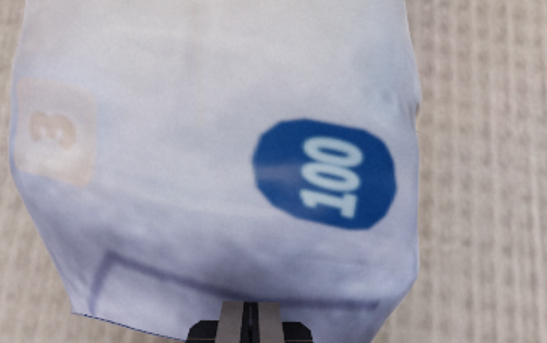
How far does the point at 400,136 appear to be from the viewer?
0.144m

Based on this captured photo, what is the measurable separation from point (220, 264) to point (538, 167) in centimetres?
16.7

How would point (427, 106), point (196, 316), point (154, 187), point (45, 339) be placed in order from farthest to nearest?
point (427, 106), point (45, 339), point (196, 316), point (154, 187)

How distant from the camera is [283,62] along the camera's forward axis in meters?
0.140

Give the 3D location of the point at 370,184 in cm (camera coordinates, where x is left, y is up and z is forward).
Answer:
(-2.1, -0.3, 14.3)

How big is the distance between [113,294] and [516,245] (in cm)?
16.1

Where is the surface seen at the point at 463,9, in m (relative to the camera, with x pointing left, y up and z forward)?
(-0.081, 0.069, 0.280)

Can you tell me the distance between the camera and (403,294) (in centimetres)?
15.0

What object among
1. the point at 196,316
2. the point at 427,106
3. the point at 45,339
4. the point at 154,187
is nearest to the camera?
the point at 154,187

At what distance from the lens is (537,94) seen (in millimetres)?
269

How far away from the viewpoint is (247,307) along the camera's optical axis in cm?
14.9

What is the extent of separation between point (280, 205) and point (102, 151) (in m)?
0.040

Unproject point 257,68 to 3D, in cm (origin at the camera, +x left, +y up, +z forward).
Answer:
(0.3, 2.2, 14.0)

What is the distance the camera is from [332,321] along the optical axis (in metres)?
0.157

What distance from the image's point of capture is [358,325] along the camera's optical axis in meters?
0.158

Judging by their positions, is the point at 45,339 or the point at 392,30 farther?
the point at 45,339

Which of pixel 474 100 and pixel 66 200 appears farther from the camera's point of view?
pixel 474 100

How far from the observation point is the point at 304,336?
0.470ft

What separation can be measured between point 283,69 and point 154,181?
0.037m

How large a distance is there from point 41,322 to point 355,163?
149mm

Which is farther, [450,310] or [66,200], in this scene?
[450,310]

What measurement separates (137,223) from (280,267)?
3.2cm

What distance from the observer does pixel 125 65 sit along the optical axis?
0.461 ft
